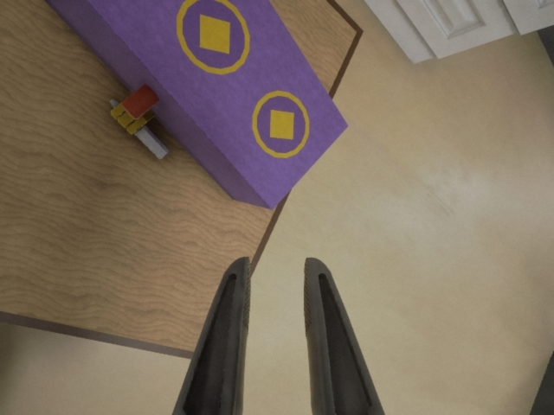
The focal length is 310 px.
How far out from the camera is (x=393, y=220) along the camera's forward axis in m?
0.900

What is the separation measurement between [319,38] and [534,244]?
1.468 meters

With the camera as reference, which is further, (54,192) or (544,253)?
(544,253)

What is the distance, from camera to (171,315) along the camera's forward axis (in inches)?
13.05

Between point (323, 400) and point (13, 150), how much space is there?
11.98 inches

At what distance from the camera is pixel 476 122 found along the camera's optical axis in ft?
3.397

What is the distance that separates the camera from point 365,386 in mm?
79

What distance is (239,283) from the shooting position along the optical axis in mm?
104

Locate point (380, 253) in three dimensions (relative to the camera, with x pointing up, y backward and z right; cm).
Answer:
(-13.3, -89.0, 29.8)

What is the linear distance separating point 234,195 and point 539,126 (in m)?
1.459

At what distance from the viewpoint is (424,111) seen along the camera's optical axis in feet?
2.983

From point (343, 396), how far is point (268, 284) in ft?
2.163

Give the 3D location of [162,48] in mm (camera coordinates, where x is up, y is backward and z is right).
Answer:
(107, -208, -77)

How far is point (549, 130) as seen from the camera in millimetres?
1278

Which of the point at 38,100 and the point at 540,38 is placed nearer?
the point at 38,100

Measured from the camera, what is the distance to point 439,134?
0.953 m

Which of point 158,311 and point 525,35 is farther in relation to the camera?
point 525,35
